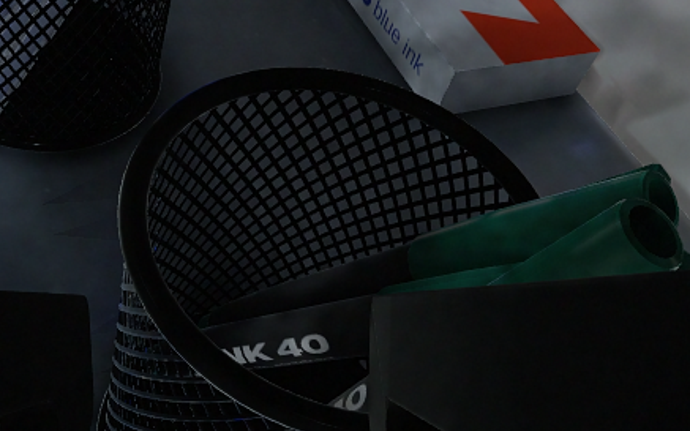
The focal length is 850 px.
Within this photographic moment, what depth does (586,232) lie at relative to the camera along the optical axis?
0.388ft

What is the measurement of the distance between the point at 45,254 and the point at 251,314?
0.246ft

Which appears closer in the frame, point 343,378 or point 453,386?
point 453,386

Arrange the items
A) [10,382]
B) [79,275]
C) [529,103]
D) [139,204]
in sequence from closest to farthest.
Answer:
[10,382], [139,204], [79,275], [529,103]

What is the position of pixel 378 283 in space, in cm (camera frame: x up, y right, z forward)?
(-1.5, 0.7, 18.4)

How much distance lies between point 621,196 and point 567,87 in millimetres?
238

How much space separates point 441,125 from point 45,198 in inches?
5.51

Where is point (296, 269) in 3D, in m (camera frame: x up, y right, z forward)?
(-0.017, -0.016, 0.274)

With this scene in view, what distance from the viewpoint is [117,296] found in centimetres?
24.8

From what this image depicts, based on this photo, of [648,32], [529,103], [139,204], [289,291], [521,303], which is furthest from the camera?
[648,32]

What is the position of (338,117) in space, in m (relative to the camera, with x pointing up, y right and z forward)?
(0.023, -0.001, 0.195)

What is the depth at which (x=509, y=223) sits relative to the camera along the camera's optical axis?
0.159 m

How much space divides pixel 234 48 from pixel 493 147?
7.01 inches

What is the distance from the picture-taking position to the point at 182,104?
0.165 metres

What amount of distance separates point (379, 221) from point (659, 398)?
268mm

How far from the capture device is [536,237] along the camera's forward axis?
154 mm

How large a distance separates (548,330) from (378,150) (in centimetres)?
16.3

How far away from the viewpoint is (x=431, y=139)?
33.3cm

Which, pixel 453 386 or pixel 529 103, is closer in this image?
pixel 453 386

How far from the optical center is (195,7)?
0.345 metres

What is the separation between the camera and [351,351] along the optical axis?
0.176 meters

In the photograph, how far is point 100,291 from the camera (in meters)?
0.248

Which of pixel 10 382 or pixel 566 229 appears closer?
pixel 10 382
